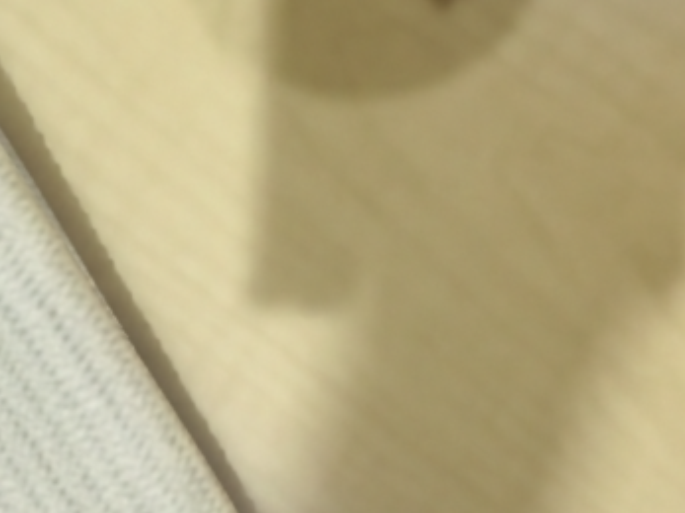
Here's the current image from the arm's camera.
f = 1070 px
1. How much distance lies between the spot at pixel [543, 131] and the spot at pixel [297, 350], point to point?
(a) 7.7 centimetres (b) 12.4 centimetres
(a)
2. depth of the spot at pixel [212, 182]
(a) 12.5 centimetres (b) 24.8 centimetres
(b)
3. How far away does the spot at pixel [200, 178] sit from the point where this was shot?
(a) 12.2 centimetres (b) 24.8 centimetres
(b)
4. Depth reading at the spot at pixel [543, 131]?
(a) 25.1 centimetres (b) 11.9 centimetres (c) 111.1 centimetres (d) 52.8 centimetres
(a)
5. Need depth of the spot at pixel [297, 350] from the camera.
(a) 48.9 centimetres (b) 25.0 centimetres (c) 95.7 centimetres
(b)
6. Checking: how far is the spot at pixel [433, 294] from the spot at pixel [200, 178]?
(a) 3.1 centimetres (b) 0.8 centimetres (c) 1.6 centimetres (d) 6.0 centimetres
(d)
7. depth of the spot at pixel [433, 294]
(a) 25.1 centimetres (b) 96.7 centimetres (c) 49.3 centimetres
(a)
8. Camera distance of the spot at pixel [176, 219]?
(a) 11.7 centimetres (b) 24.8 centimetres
(b)
